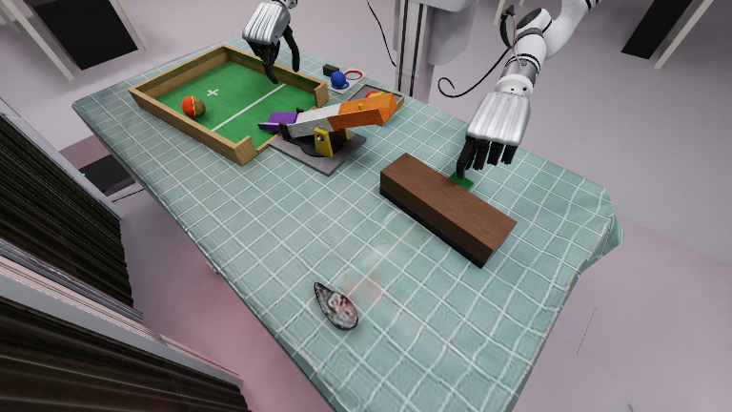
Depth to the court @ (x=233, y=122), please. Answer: 73.5 cm
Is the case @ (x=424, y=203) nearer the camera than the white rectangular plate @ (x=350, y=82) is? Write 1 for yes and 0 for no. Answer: 1
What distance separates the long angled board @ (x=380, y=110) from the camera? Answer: 49.8 cm
